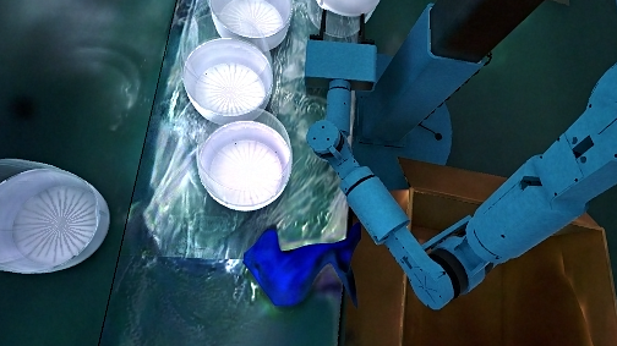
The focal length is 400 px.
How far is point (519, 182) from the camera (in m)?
0.447
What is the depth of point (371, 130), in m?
1.298
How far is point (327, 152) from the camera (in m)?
0.675
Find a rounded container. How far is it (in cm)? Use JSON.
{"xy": [48, 218], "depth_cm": 67.8}
